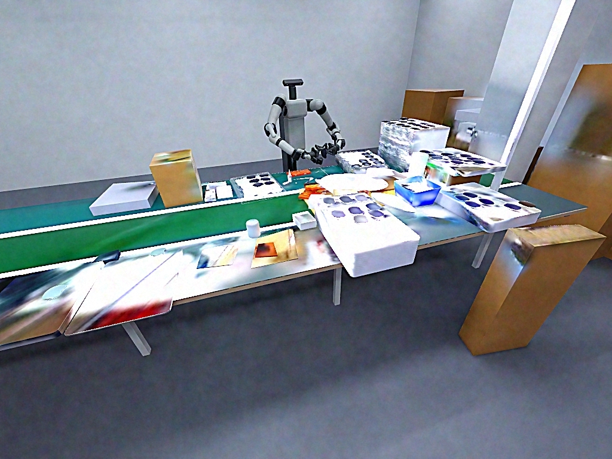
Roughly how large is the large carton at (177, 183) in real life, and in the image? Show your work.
True size ≈ 38.6 cm
Endpoints: (168, 151), (183, 204)
Size in pixels = sqrt((183 - 168)^2 + (204 - 151)^2) = 55 px
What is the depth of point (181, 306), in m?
1.92
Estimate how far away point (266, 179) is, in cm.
196.7
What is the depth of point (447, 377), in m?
1.41
